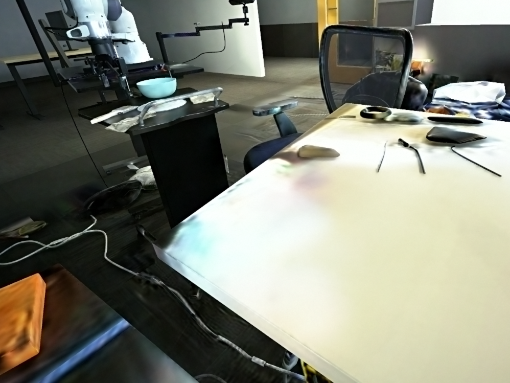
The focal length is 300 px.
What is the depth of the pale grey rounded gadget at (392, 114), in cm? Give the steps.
Actual size ≈ 15.6 cm
Endpoints: (360, 111), (424, 118)
Size in pixels = √((424 − 360)² + (118 − 111)²) = 64 px
Depth = focal length × actual size / size in pixels = 300 × 15.6 / 64 = 73.1 cm
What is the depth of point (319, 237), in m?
0.395
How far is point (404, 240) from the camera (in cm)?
37.7
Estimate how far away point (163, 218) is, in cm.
175.2
